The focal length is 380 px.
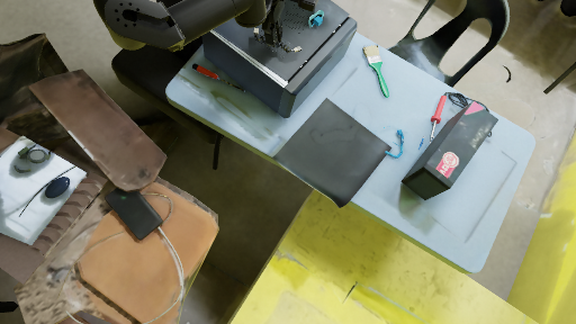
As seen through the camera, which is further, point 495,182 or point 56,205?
point 495,182

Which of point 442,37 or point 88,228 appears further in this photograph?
point 442,37

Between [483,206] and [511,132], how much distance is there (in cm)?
31.2

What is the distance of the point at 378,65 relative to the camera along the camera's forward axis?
1.345 metres

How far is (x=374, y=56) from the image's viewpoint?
1.353m

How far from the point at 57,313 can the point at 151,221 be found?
324 mm

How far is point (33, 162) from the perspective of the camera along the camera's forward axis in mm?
1033

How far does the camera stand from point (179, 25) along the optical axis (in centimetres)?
73.9

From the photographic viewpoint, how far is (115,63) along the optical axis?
1710 mm

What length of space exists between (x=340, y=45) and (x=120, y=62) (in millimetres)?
1061

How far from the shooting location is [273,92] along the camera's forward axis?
1150mm

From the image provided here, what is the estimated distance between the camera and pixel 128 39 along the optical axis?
697 millimetres

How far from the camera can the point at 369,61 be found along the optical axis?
4.414 ft

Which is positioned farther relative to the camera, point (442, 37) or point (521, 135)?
point (442, 37)

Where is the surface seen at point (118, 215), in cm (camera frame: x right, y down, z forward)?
(-47.0, 14.8, 105.7)

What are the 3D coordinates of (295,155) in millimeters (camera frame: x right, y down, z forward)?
(23, -20, 1204)

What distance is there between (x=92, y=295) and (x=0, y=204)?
34.8 centimetres
